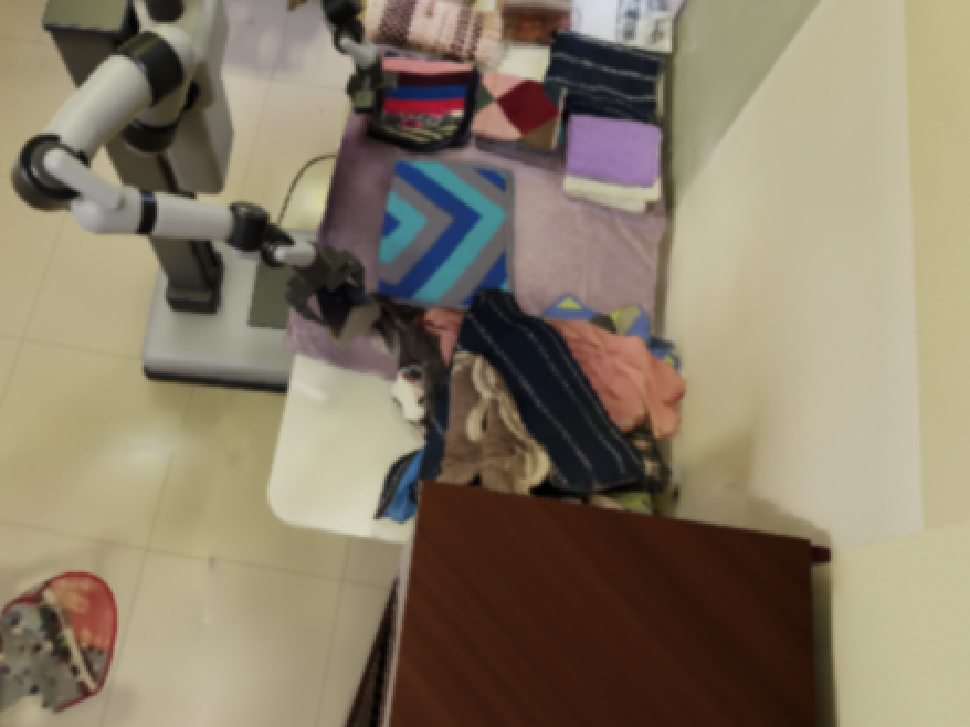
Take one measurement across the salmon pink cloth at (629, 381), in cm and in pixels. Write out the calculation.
Physical span ~ 28.5 cm
Edges: (569, 320), (675, 427)
Apparent span = sqrt((675 - 569)**2 + (427 - 320)**2) = 151 px
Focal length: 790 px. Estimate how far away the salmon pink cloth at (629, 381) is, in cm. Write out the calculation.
Distance = focal length * physical span / apparent span = 790 * 28.5 / 151 = 149.1 cm
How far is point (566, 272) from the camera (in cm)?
169.9
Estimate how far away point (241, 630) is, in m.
2.125
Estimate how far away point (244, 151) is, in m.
2.620
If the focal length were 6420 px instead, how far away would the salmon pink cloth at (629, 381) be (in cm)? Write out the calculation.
Distance = focal length * physical span / apparent span = 6420 * 28.5 / 151 = 1211.7 cm
